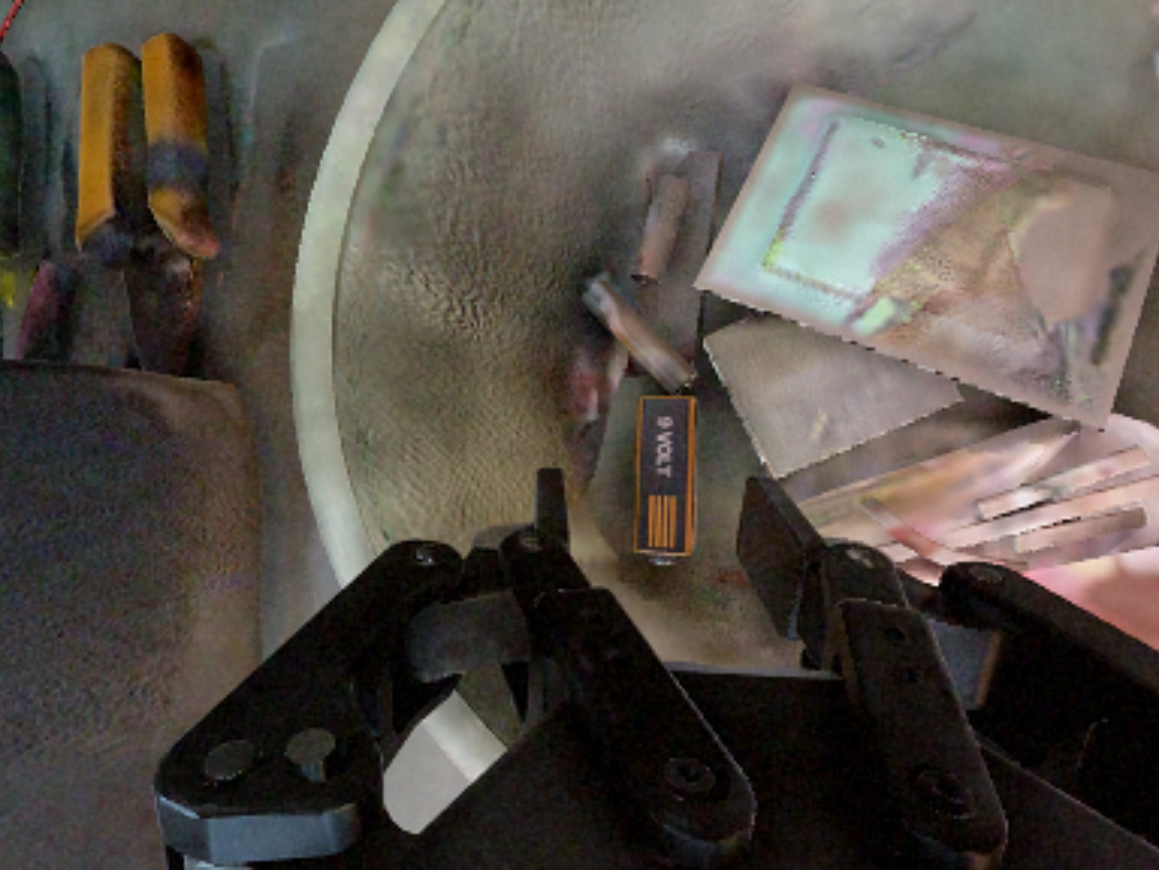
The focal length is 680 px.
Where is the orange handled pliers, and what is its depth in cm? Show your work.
Location: (122, 137)
Edge pixels: (78, 213), (208, 202)
Size in pixels = sqrt((208 - 78)**2 + (213 - 202)**2) = 130 px
Actual size ~ 4.9 cm
Depth = focal length * actual size / size in pixels = 680 * 4.9 / 130 = 25.6 cm
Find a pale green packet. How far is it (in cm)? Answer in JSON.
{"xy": [922, 282], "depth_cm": 17.6}
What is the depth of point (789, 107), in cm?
20.7
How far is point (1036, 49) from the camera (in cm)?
18.9
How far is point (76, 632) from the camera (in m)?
0.194
